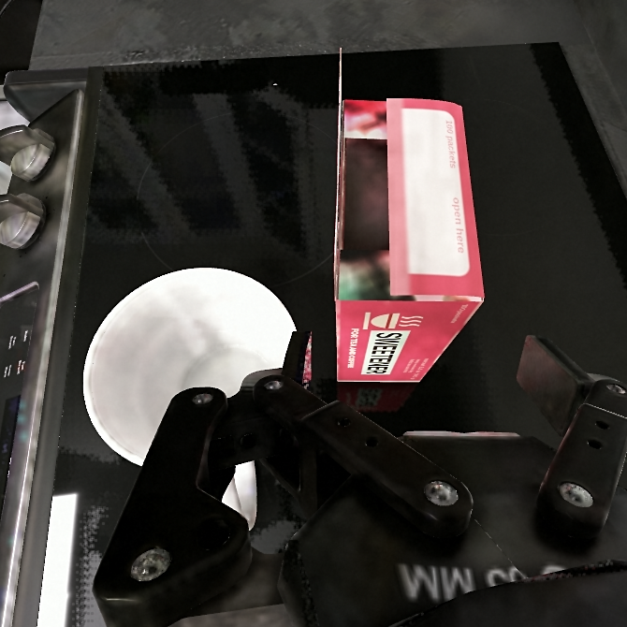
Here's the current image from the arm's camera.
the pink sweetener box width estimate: 7.9 centimetres
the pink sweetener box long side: 18.0 centimetres
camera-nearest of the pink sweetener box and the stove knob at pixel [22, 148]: the pink sweetener box
